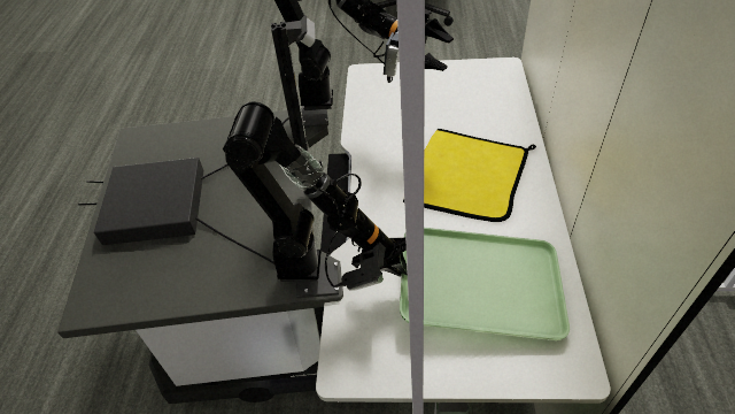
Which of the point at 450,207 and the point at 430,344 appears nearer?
the point at 430,344

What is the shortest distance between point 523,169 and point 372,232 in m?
0.587

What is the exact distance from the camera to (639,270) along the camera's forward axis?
93.8 cm

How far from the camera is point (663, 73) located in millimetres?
827

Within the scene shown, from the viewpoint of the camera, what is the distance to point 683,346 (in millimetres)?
1889

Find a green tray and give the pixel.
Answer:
(493,294)

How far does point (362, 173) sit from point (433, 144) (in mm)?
230

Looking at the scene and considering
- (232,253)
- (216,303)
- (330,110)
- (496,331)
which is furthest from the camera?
(330,110)

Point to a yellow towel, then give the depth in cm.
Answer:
(451, 166), 150.1 cm

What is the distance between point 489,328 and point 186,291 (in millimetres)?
704

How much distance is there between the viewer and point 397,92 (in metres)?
1.757

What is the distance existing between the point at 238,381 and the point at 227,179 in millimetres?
697

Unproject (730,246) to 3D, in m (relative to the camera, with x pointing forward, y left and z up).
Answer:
(0.669, -0.455, -0.050)

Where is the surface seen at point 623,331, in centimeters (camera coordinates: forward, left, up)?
(101.8, -48.7, -23.7)

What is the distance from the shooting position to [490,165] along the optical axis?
149.3 cm

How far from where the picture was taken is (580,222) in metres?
1.239

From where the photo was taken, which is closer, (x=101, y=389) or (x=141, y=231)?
(x=141, y=231)

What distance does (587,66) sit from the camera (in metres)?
1.172

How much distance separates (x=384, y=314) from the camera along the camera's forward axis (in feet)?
3.982
